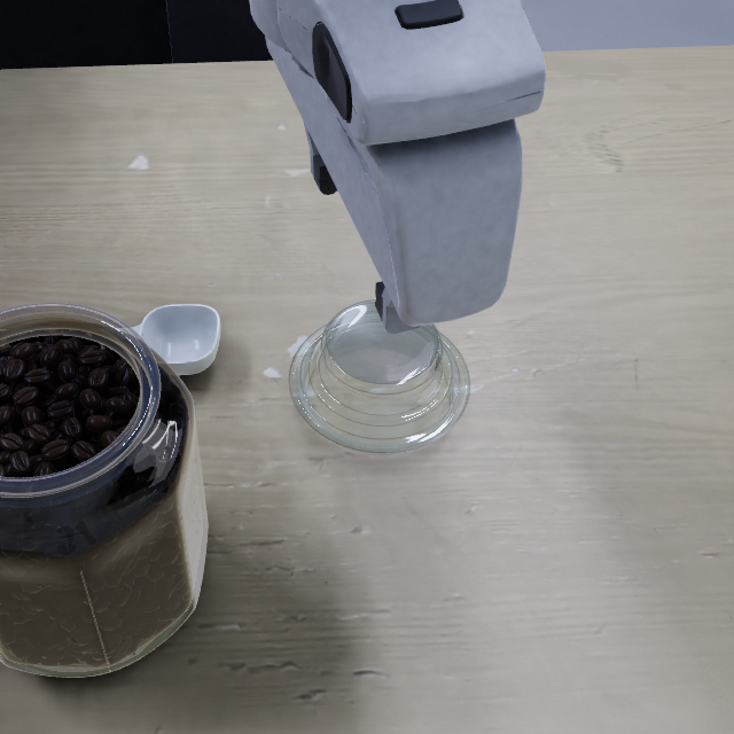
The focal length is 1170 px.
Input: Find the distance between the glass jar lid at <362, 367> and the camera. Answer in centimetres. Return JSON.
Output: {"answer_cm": 58.7}
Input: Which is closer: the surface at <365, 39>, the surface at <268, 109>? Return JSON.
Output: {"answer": "surface at <365, 39>"}
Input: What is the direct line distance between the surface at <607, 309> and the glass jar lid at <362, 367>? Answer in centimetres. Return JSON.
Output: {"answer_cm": 17.4}
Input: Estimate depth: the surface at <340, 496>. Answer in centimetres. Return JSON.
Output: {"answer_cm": 58.9}
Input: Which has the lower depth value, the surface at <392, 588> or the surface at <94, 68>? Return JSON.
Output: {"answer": "surface at <392, 588>"}
